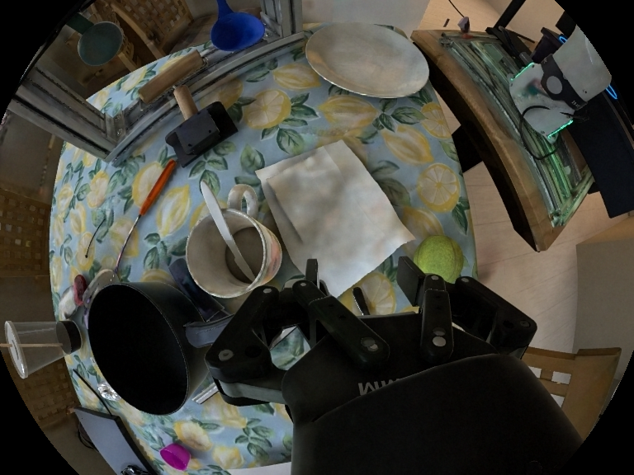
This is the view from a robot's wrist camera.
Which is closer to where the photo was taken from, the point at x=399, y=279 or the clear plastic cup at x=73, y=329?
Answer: The point at x=399, y=279
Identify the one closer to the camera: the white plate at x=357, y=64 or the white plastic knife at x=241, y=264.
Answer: The white plastic knife
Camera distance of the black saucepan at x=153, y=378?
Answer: Approximately 26.6 cm
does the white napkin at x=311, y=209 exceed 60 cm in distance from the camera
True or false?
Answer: False
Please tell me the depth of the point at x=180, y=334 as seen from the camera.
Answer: Approximately 21.0 cm
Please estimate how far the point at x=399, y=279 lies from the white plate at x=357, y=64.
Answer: Approximately 36.9 cm
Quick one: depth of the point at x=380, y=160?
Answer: Approximately 31.2 cm
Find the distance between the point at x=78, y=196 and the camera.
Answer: Approximately 30.4 cm
